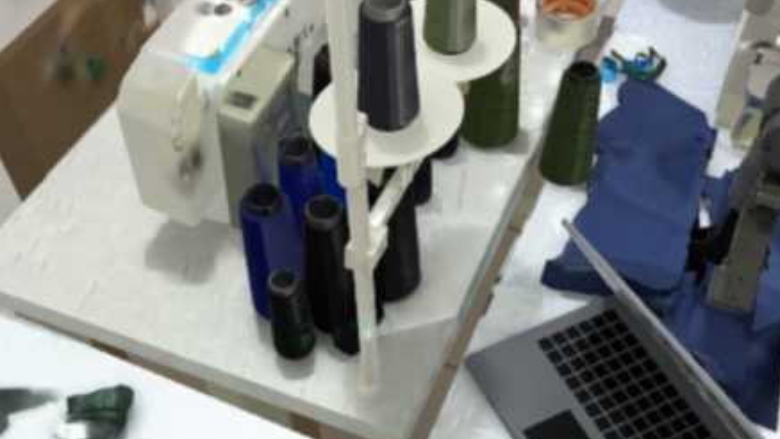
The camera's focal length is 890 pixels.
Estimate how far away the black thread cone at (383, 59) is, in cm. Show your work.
Real span ~ 4.7 cm
Edges: (356, 59), (415, 59)
Span in pixels = 415 - 356 = 59 px
Distance from the camera = focal length * real span / span in pixels = 890 * 4.7 / 59 = 70.9 cm
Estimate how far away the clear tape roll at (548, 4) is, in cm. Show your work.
Real span ~ 8.8 cm
Edges: (535, 11), (597, 21)
Span in pixels = sqrt((597 - 535)**2 + (21 - 11)**2) = 63 px
Distance from the camera = focal length * real span / span in pixels = 890 * 8.8 / 63 = 124.3 cm
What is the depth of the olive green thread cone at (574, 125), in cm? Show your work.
Real span ~ 16.1 cm
Edges: (560, 185), (591, 62)
Span in pixels = sqrt((591 - 560)**2 + (185 - 62)**2) = 127 px
Distance from the camera = focal length * real span / span in pixels = 890 * 16.1 / 127 = 112.8 cm
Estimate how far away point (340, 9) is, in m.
0.573
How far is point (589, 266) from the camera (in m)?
1.025
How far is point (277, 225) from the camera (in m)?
0.871
